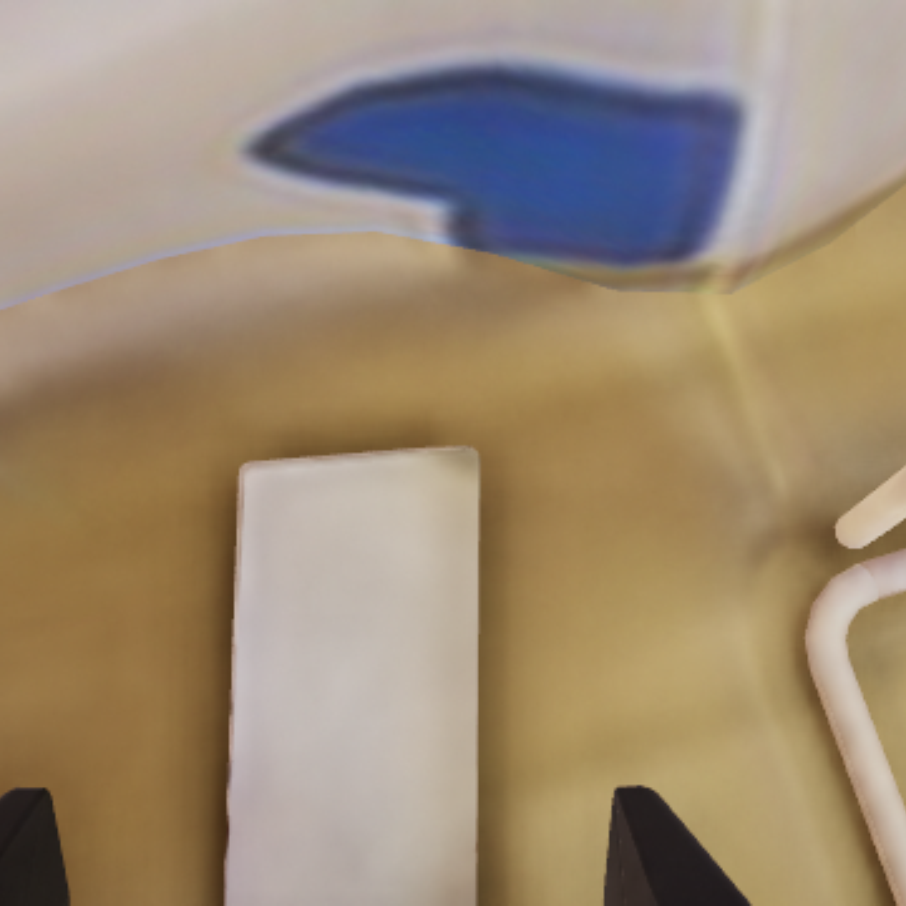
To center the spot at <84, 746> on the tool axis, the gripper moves 0.029 m to the left and 0.016 m down.
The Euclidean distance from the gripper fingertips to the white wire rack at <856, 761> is 0.058 m.
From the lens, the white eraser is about 0.135 m away.
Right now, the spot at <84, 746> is 0.044 m from the gripper tips.
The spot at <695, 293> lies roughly 0.076 m from the fingertips.
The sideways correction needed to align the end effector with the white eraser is 0.003 m to the right.
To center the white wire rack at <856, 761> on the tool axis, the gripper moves 0.051 m to the right and 0.014 m down.
